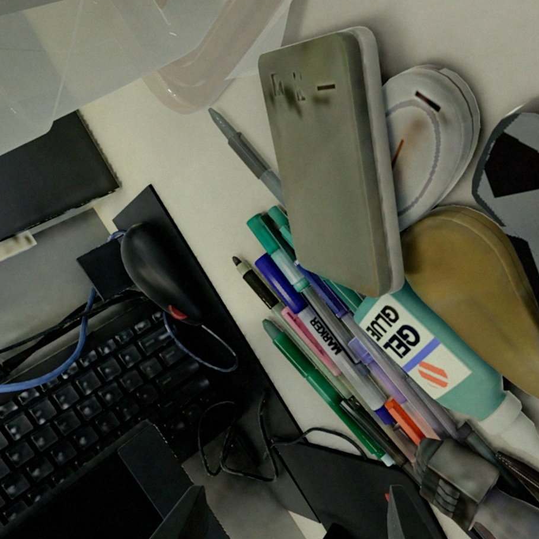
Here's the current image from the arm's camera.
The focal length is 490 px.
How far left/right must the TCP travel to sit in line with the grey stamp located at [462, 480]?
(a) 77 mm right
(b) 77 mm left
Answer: a
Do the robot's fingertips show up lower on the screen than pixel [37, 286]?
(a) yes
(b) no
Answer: a
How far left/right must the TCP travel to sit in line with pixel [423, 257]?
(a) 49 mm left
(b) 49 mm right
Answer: b
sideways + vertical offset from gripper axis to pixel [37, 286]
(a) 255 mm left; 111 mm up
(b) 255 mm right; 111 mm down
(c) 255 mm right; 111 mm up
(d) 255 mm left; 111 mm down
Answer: d
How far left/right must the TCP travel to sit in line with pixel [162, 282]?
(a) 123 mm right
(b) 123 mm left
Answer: b
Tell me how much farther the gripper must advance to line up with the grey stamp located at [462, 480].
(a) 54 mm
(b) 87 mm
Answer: b
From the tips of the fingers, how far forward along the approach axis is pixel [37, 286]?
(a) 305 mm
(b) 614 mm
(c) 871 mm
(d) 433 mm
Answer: a
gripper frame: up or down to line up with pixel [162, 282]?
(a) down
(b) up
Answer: a
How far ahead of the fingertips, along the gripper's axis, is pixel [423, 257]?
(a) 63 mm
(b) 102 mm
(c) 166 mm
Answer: b
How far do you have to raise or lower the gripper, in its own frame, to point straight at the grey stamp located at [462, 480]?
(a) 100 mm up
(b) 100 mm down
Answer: b
